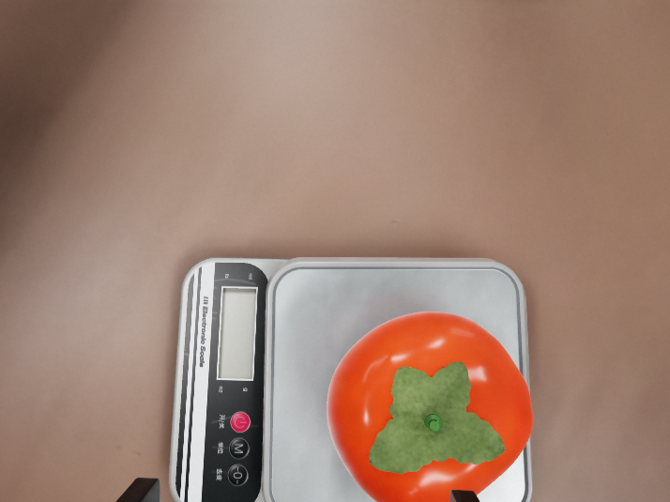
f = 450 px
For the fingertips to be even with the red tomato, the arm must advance 3.3 cm.
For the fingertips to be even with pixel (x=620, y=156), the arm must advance 16.3 cm.
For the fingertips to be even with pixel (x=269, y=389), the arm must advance 9.5 cm.
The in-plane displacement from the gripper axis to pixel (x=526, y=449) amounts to 11.2 cm right and 2.4 cm down.
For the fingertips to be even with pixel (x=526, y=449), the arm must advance 9.3 cm.
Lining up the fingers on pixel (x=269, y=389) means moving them 2.7 cm left and 0.8 cm up.
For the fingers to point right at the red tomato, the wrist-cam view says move up.
